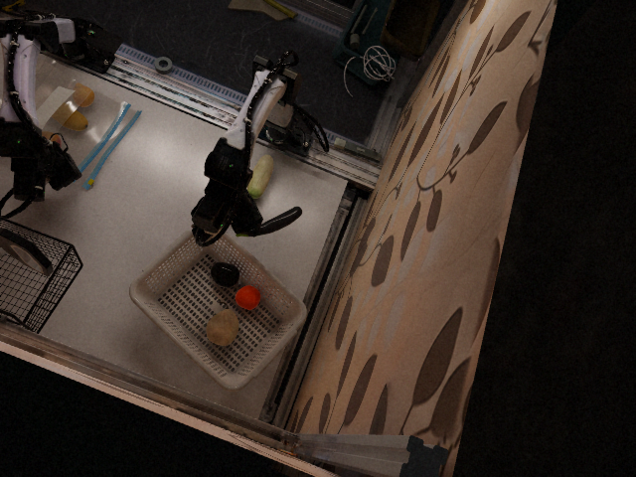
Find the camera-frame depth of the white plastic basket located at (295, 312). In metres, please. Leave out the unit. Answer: 1.24
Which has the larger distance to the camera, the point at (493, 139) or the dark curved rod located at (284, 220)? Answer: dark curved rod located at (284, 220)
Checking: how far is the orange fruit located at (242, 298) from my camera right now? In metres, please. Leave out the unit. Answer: 1.25
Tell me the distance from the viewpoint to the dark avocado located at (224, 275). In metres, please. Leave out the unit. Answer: 1.25
